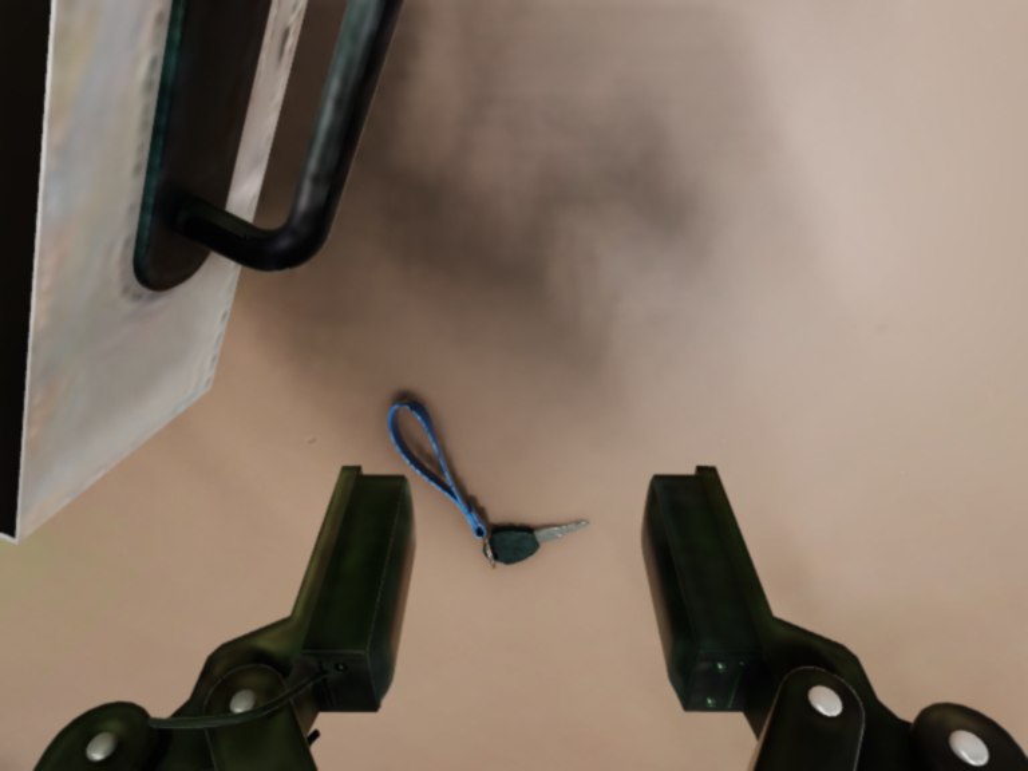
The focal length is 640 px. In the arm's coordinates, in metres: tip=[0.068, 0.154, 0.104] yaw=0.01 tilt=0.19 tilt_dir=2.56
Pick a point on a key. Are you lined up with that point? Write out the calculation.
Key: pixel (521, 537)
Spot straight below the gripper: (574, 279)
Gap right in the picture ≈ -0.025 m
Gap up in the picture ≈ -0.155 m
Picture right, in the arm's axes = (cos(yaw), sin(yaw)) = (cos(0.01), sin(0.01)) = (1.000, 0.010)
Picture up, in the arm's axes = (-sin(yaw), cos(yaw)) = (-0.010, 1.000)
Move = gap right × picture right + gap up × picture up = -0.025 × (1.000, 0.010) + (-0.155) × (-0.010, 1.000) = (-0.023, -0.155) m
Goal = tip + move = (0.068, 0.154) + (-0.023, -0.155) = (0.045, -0.001) m
Length of the move = √((-0.023)² + (-0.155)²) = 0.157 m
Lined up (within 0.02 m)? 0.157 ≥ 0.02, so no
